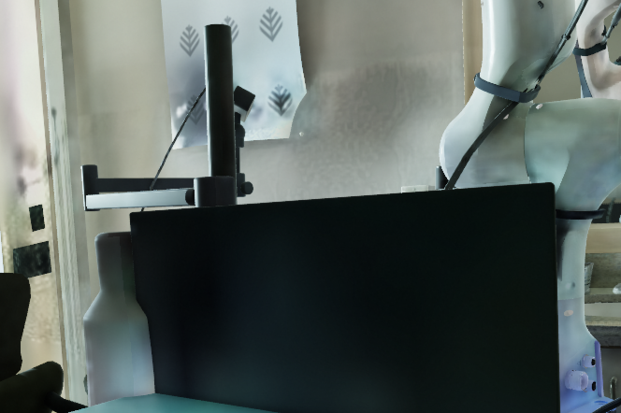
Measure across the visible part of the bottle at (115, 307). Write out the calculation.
Actual size ≈ 15.7 cm
Endpoints: (111, 231), (121, 397)
Apparent size = √((121 − 111)² + (397 − 231)²) = 166 px
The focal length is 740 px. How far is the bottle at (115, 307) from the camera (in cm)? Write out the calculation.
Depth = focal length × actual size ÷ apparent size = 740 × 15.7 ÷ 166 = 70.0 cm
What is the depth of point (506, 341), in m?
0.48
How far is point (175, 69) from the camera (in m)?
2.17
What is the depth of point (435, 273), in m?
0.51
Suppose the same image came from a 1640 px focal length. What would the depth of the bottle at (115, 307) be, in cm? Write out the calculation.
Depth = focal length × actual size ÷ apparent size = 1640 × 15.7 ÷ 166 = 155.1 cm
